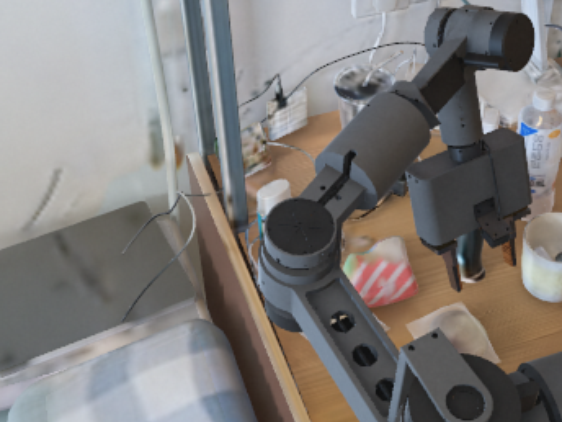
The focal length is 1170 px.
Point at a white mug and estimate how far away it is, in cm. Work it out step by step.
Position in the image: (541, 231)
Endpoints: (553, 302), (560, 212)
Span in pixels = √((560 − 553)² + (302 − 212)²) = 90 px
Actual span ≈ 11.3 cm
Depth = focal length × actual span / span in pixels = 1170 × 11.3 / 90 = 146.9 cm
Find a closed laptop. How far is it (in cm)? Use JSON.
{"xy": [80, 306], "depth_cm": 159.5}
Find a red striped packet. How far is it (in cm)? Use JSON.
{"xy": [374, 269], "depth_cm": 149.1}
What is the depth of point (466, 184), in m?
1.280
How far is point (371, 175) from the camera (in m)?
1.066
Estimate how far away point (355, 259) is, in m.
1.503
